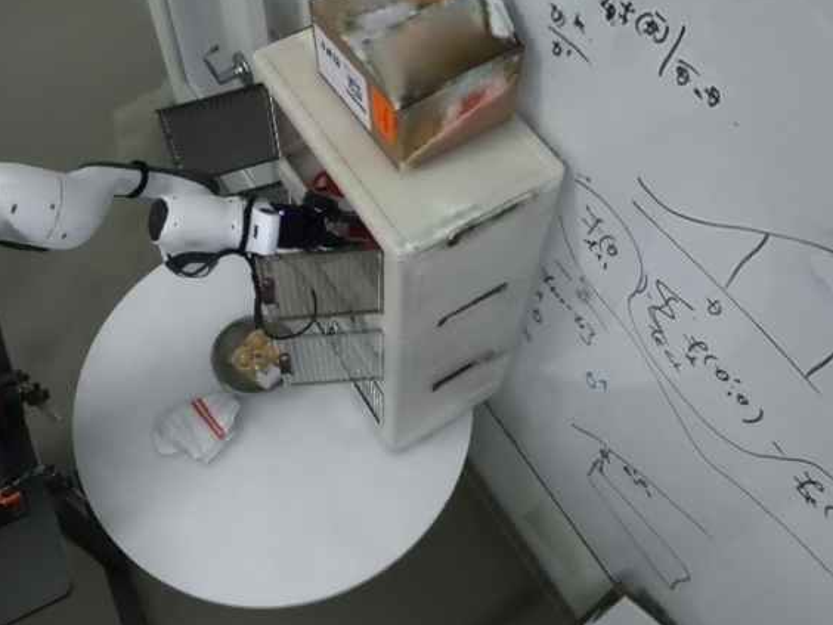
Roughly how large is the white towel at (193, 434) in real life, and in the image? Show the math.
True span ~ 19.2 cm
Edges: (159, 452), (234, 414)
Span in the image = sqrt((234 - 159)**2 + (452 - 414)**2) = 84 px
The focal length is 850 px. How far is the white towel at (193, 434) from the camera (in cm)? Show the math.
Depth = focal length * true span / span in the image = 850 * 19.2 / 84 = 194.3 cm
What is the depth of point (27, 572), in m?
1.479
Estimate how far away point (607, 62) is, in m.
1.098
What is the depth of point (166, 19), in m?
2.810
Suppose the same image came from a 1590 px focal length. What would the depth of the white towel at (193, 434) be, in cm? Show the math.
Depth = focal length * true span / span in the image = 1590 * 19.2 / 84 = 363.4 cm
